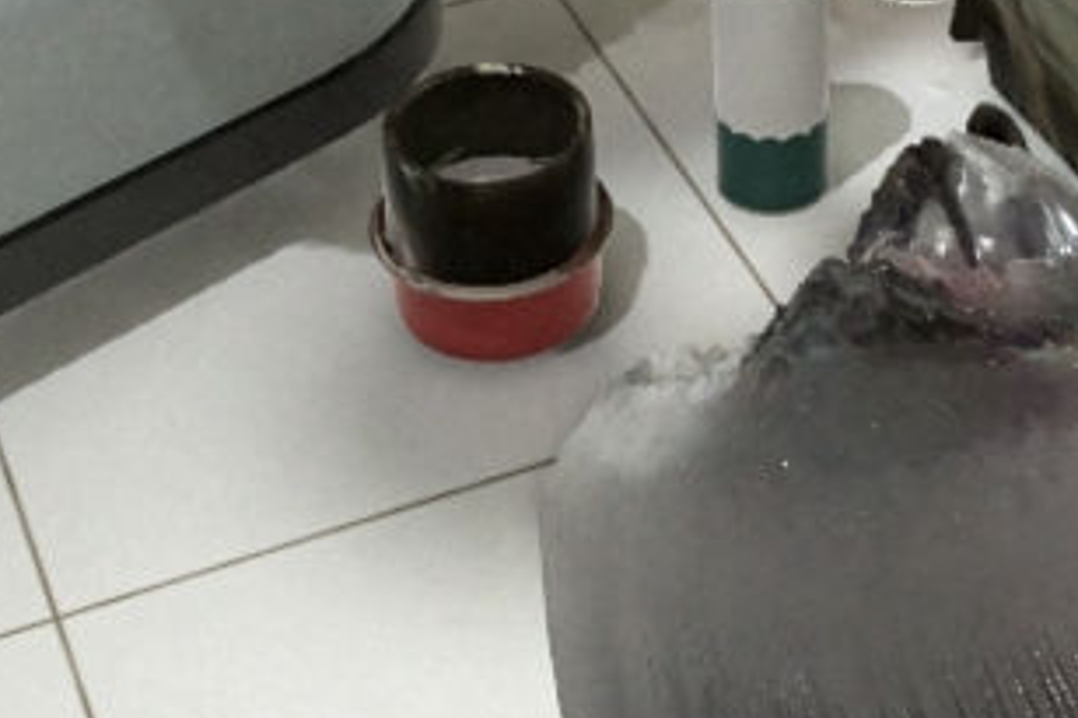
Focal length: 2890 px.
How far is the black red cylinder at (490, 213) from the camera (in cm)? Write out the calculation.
Actual span ≈ 16.4 cm
Edges: (490, 63), (490, 363)
Span in the image = 363 − 63 = 300 px
Depth = focal length × actual span / span in the image = 2890 × 16.4 / 300 = 158.0 cm
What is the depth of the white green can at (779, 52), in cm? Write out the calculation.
Actual span ≈ 6.3 cm
Edges: (714, 52), (828, 52)
Span in the image = 828 − 714 = 114 px
Depth = focal length × actual span / span in the image = 2890 × 6.3 / 114 = 159.7 cm
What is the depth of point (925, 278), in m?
1.504
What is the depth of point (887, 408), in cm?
142.5
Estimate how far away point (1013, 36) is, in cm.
170.4
